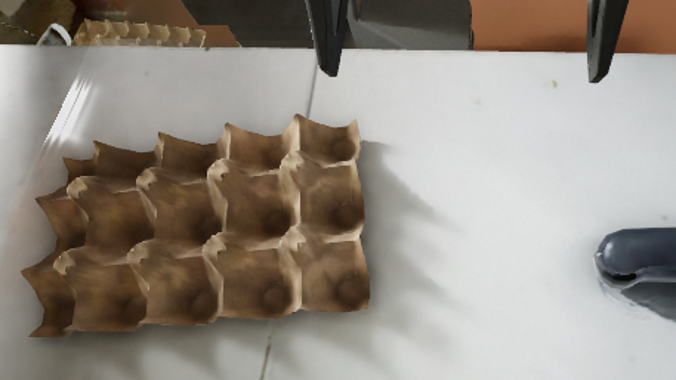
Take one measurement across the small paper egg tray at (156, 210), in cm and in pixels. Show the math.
Real span ≈ 21.3 cm
Opposite edges: (56, 236), (365, 209)
Span in the image = √((365 − 56)² + (236 − 209)²) = 310 px
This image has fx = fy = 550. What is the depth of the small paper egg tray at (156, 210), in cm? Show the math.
Distance from the camera = focal length × real span / span in the image = 550 × 21.3 / 310 = 37.8 cm
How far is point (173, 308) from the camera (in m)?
0.335
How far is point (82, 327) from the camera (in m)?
0.326
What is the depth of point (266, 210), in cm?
36.0
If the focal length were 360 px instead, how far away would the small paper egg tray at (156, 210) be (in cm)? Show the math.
Distance from the camera = focal length × real span / span in the image = 360 × 21.3 / 310 = 24.7 cm
